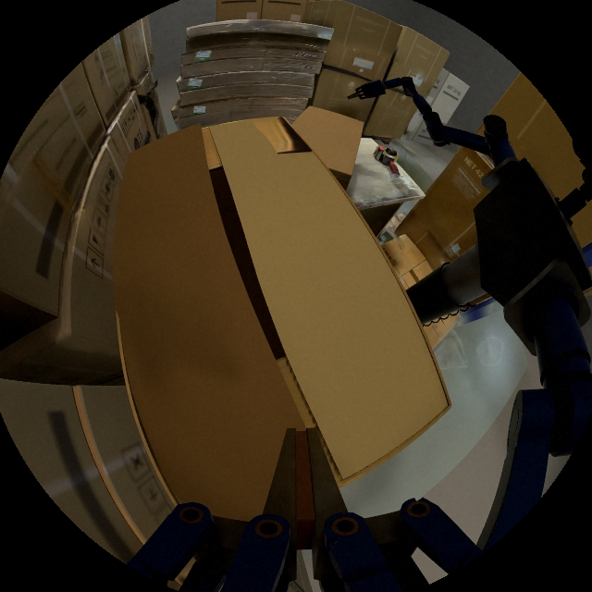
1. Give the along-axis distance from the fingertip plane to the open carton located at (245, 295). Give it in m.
0.097 m.
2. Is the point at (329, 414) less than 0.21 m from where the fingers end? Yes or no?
Yes.
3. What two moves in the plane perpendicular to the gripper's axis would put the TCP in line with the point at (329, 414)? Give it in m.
Right 0.027 m and down 0.024 m.
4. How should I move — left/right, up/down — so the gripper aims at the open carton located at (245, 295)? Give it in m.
Left 0.047 m and up 0.081 m.
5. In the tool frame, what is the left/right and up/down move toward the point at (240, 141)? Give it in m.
Left 0.092 m and up 0.334 m.
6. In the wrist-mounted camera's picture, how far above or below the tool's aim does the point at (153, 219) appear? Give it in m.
Up 0.173 m.
